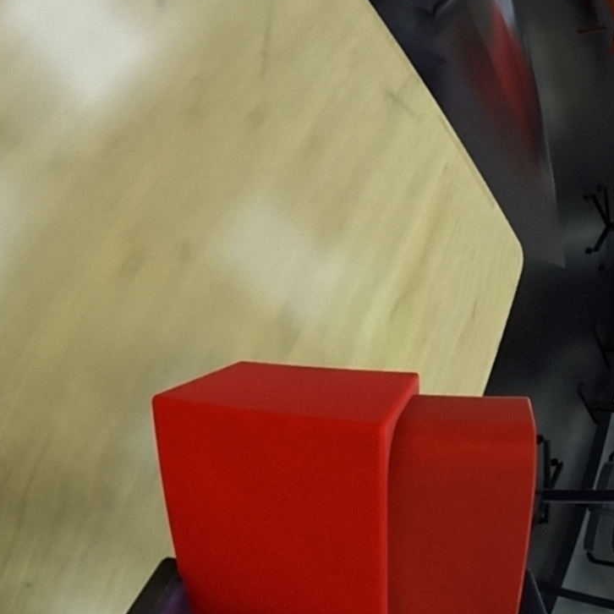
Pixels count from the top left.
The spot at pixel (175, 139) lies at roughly 19.4 cm from the camera.
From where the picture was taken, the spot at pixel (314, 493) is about 6.7 cm away.
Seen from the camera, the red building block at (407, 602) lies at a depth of 6.5 cm.
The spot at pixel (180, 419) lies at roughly 7.4 cm from the camera.
